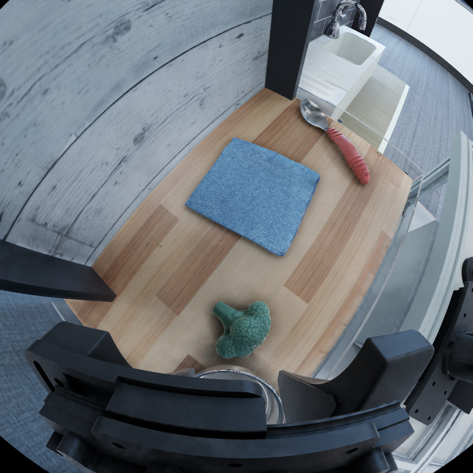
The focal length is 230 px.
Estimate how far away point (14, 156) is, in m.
0.08
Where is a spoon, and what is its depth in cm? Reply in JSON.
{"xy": [351, 155], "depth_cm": 22.3}
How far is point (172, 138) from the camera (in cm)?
20.1
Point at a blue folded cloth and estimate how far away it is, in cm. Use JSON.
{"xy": [251, 184], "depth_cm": 22.5}
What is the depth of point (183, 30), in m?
0.11
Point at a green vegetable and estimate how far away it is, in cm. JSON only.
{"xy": [238, 337], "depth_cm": 16.2}
